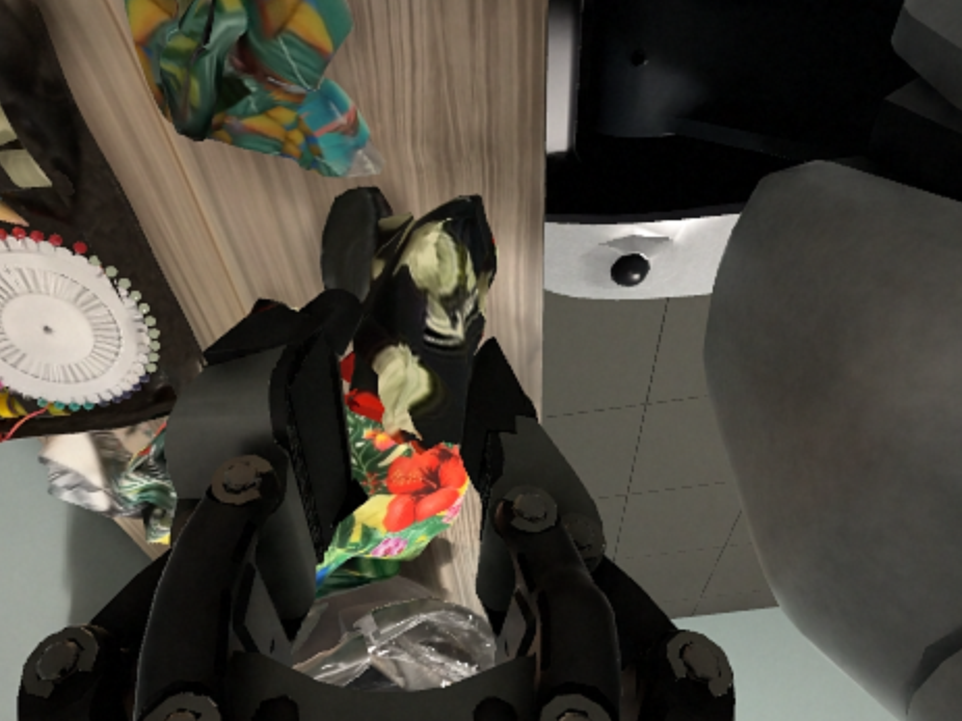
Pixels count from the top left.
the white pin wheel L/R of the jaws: left
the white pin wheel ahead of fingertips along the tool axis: 7.4 cm
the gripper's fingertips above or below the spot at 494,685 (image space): above
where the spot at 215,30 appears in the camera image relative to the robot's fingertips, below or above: above
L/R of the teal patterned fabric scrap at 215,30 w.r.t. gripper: left
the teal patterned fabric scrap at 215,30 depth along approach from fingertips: 8.6 cm
